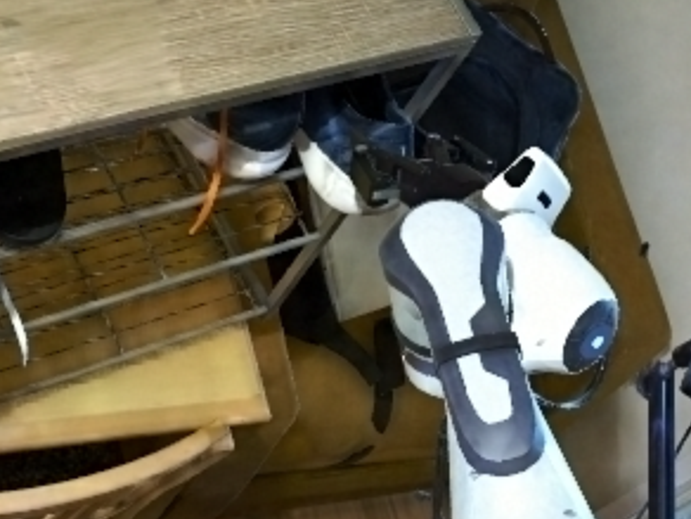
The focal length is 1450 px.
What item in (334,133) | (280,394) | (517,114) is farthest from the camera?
(517,114)

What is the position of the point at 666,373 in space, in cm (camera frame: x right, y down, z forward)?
(32.4, 11.4, 144.0)

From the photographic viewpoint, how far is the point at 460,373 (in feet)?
3.423

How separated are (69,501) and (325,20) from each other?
1.983 feet

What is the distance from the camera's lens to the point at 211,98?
4.077 feet

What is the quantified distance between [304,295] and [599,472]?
24.94 inches

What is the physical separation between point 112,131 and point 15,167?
0.196 m

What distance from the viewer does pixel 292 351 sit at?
7.375 feet

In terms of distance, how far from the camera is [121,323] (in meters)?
1.819

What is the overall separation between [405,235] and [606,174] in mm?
1292

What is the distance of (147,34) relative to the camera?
1.252m

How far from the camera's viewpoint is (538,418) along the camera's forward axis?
1.021 meters

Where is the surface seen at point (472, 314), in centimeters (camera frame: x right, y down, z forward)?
(9.4, 4.0, 107.2)

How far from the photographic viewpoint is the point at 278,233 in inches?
87.72

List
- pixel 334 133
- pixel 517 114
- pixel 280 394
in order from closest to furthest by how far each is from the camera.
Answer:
pixel 334 133 < pixel 280 394 < pixel 517 114

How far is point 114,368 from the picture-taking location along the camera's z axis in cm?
178.6

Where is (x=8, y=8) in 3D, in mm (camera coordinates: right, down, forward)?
(-273, -203, 1213)

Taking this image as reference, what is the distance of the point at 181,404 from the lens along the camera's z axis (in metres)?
1.795

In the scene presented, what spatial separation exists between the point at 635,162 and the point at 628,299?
250 mm

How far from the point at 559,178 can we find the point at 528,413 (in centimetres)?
32.3

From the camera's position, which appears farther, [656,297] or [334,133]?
[656,297]
